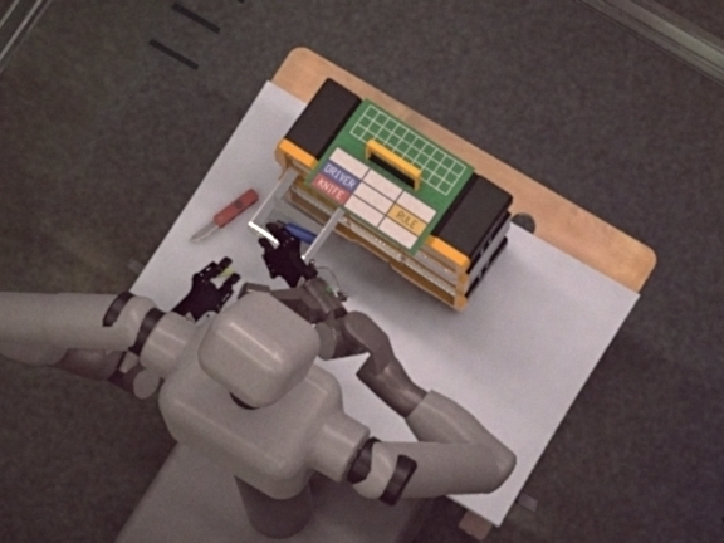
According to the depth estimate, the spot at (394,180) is 450 cm from the camera.
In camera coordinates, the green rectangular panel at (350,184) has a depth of 450 cm.
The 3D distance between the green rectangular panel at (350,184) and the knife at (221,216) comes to 39 cm.
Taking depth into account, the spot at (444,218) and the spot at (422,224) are 4 cm apart.
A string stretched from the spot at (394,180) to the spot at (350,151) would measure 9 cm.
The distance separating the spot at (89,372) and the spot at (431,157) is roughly 69 cm.
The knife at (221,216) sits 480 cm from the camera.
